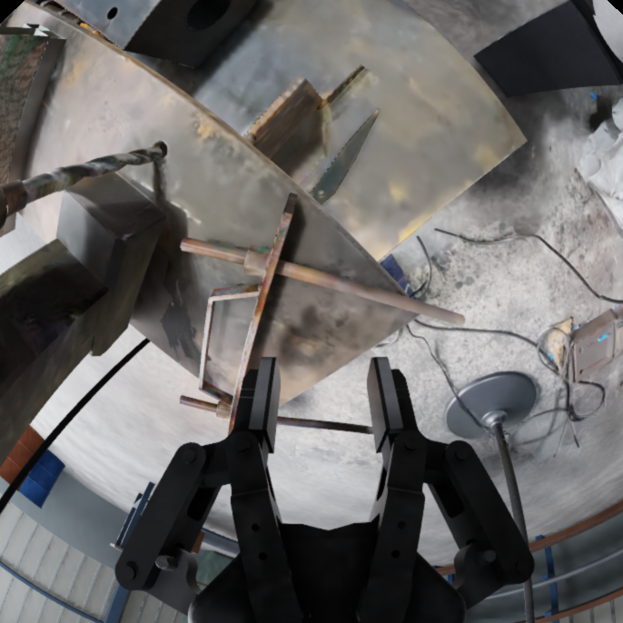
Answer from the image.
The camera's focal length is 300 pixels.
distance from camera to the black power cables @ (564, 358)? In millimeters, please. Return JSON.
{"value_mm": 853}
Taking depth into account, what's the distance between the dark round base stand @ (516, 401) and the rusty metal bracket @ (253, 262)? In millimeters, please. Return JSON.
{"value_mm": 1257}
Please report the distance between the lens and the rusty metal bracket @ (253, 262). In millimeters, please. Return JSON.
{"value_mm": 205}
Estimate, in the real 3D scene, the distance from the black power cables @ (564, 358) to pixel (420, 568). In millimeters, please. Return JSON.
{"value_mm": 1227}
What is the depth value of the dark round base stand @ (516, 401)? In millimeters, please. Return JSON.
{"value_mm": 1003}
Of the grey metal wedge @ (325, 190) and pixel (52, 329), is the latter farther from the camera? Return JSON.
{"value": false}
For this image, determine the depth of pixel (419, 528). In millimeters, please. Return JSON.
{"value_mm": 66}
